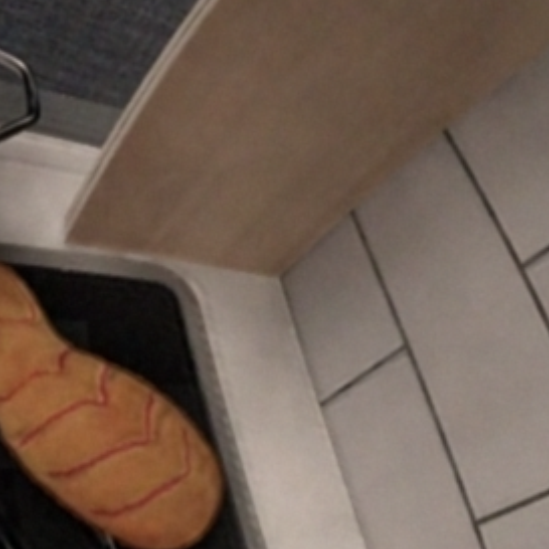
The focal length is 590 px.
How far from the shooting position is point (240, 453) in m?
0.143

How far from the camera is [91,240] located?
0.153 metres

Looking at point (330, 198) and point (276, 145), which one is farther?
point (330, 198)

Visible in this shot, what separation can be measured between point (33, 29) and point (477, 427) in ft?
0.727

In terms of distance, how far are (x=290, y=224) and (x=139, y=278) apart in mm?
47

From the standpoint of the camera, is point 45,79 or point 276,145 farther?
point 45,79

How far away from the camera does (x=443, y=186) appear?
15.1cm

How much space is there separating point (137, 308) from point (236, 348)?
0.107 ft

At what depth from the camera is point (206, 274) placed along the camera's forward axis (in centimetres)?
17.6

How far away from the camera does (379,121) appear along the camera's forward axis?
14.6cm

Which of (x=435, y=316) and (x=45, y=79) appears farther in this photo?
(x=45, y=79)

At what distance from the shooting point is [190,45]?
0.376 ft

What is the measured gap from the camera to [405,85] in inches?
5.39

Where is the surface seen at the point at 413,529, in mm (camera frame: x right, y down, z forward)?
(35, 65, 138)

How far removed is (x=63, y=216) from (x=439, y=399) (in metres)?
0.111

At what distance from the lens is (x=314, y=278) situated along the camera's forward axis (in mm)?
183

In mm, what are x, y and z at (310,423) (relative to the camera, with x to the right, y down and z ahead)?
(10, 43, 165)

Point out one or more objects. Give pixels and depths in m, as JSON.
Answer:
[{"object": "orange toy", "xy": [97, 405], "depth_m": 0.098}]
